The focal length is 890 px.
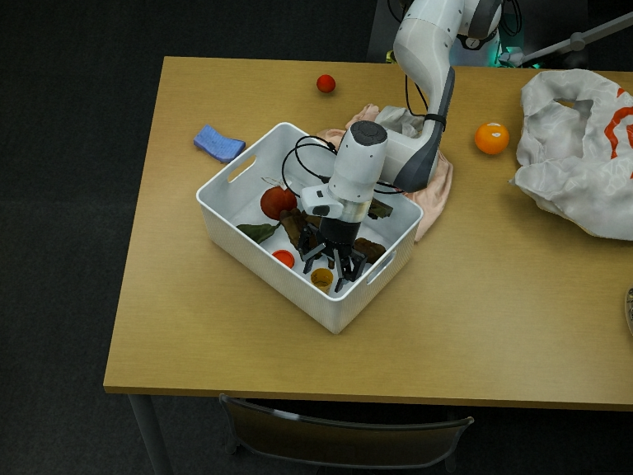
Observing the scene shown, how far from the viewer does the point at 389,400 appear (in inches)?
67.10

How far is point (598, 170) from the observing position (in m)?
1.871

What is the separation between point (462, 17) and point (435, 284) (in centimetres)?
54.9

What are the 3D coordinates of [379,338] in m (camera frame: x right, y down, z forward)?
(0.125, 0.200, 1.761)

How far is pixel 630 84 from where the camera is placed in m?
2.195

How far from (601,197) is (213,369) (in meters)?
0.874

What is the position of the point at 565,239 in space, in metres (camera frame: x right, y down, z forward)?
(0.535, 0.004, 1.912)

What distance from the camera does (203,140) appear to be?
2.036 metres

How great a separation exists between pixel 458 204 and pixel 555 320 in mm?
340

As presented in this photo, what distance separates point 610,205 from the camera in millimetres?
1857

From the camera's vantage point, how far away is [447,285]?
6.028ft

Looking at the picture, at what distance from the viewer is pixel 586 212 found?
1.852m

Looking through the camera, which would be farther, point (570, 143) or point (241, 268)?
point (570, 143)

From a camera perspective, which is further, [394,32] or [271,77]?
[394,32]

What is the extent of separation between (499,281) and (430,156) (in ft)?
1.144

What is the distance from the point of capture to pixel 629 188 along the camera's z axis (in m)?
1.851
